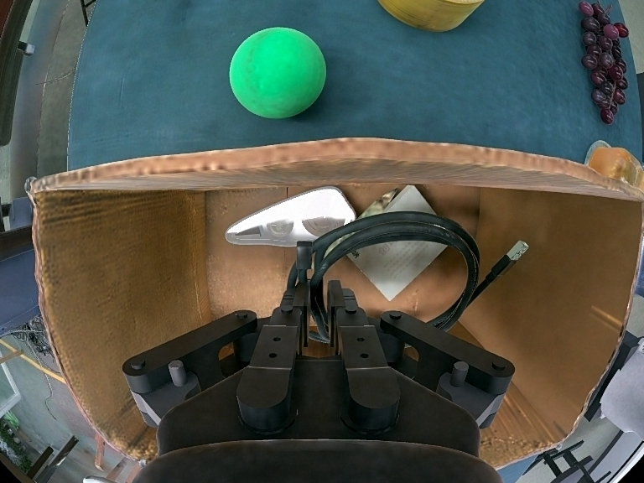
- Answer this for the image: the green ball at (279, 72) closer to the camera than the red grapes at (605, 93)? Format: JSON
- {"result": true}
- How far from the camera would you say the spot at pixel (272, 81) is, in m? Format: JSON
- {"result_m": 0.140}
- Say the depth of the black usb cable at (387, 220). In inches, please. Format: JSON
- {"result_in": 5.2}
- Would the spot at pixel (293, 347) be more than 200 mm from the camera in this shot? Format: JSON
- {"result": false}
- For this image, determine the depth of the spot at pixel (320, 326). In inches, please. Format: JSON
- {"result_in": 6.6}
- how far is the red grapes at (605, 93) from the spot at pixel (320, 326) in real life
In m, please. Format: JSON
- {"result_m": 0.377}
